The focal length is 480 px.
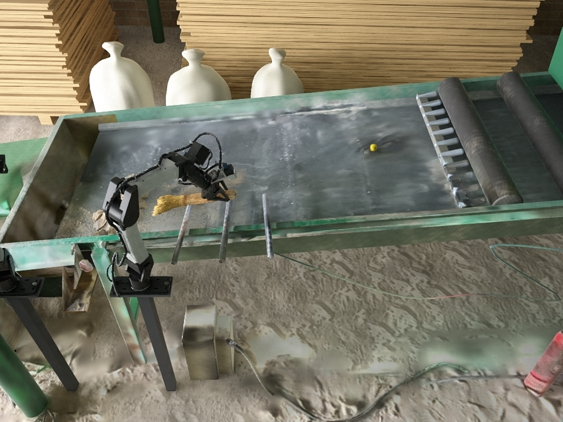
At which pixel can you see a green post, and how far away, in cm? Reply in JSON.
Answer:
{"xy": [33, 404], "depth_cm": 210.0}

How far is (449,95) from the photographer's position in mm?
2154

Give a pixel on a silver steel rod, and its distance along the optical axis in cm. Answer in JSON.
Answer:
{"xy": [264, 204], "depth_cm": 178.1}

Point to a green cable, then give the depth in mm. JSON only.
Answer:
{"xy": [445, 364], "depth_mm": 2433}

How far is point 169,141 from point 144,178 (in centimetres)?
85.7

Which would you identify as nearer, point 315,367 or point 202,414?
point 202,414

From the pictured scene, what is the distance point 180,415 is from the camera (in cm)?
222.9

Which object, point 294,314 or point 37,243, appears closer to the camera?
point 37,243

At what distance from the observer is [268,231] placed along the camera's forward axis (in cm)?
168.6

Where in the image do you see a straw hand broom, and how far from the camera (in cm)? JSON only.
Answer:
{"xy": [171, 201], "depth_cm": 173.4}

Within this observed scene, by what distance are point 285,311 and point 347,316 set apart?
0.335 m

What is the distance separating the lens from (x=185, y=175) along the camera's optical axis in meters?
1.589

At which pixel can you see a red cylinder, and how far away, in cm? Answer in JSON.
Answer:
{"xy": [534, 380], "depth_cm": 228.7}

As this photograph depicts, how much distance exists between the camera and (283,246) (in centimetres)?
183.4

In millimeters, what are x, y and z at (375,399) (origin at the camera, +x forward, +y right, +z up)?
(2288, 446, -893)

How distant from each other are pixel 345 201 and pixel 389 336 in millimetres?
1010

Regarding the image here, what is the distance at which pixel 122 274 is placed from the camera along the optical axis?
277.1cm

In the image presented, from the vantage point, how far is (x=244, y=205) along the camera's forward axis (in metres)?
1.932

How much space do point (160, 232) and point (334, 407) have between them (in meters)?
1.213

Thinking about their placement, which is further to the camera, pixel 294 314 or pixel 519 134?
pixel 294 314

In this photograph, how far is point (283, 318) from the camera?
260.4cm

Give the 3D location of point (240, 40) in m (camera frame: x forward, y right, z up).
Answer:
(3.374, -0.286, 1.190)
